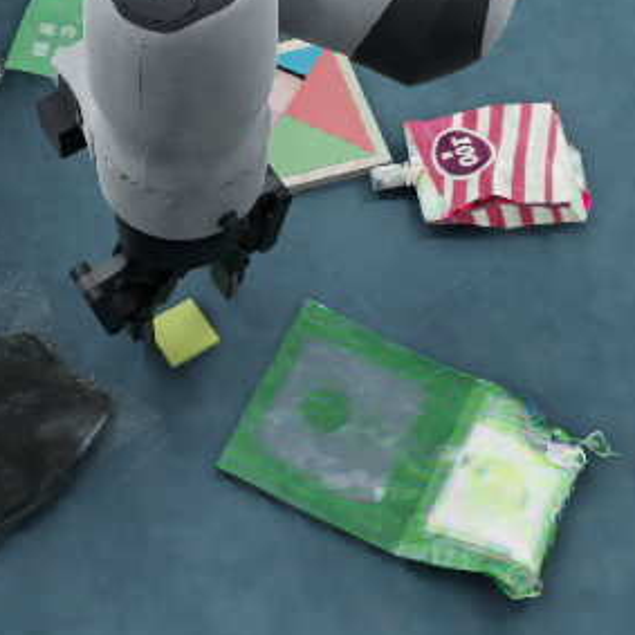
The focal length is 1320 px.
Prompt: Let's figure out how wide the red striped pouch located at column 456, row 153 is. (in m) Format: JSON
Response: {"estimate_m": 0.084}

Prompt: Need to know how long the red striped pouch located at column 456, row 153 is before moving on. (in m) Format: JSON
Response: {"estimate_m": 0.126}

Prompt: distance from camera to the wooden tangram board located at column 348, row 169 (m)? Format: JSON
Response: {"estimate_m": 0.906}

